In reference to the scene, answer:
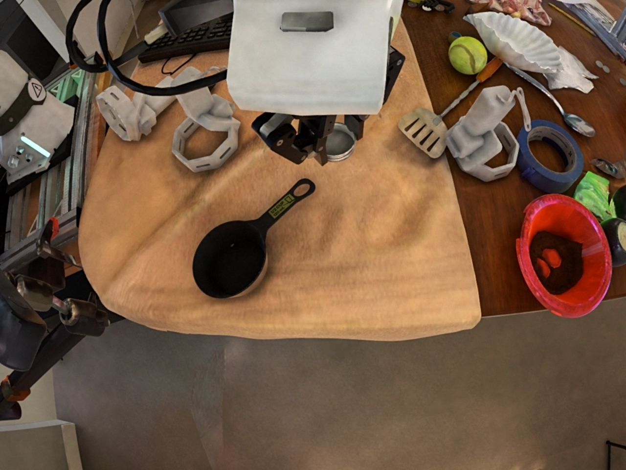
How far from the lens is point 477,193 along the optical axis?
378mm

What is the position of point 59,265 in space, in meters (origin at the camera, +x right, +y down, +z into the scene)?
(-0.438, 0.053, 0.440)

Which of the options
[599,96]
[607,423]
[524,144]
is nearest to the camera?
[524,144]

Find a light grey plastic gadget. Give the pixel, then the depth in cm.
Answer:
(473,146), 34.8 cm

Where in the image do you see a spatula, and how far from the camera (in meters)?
(427, 114), 0.406 meters

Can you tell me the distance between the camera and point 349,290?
35.0cm

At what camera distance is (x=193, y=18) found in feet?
0.542

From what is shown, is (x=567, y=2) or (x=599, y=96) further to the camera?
(x=567, y=2)

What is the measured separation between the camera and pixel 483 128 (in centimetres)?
32.8

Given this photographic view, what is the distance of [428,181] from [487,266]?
12.7 cm

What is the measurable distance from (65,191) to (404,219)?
1.847ft

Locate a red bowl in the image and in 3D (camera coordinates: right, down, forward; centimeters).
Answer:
(562,242), at (32.7, 0.9, 33.8)

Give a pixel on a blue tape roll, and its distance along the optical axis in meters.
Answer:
(571, 155), 0.354 meters

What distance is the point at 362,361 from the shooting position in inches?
41.30

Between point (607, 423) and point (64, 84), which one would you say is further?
point (607, 423)

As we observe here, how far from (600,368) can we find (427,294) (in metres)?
1.297

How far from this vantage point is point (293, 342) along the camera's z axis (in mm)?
1096

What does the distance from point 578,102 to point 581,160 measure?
18.3cm

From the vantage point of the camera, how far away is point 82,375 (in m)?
1.115

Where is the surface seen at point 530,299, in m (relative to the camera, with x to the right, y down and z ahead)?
(0.263, 0.078, 0.326)

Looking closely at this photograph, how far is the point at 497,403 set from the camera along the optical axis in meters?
0.932
